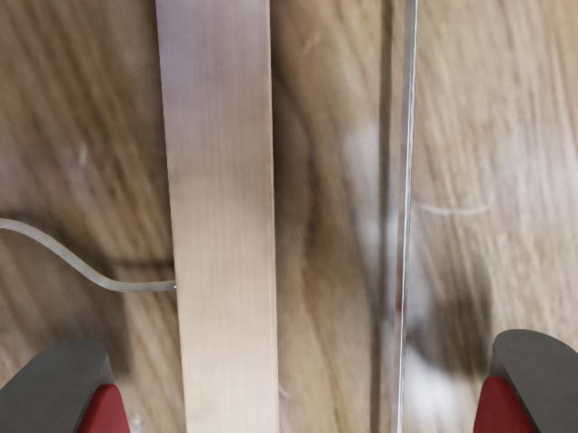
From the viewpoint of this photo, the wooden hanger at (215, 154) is 10 cm away.
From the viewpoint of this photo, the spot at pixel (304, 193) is 12 cm away.
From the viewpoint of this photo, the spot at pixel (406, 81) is 10 cm away.
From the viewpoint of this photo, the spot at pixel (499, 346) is 10 cm away.
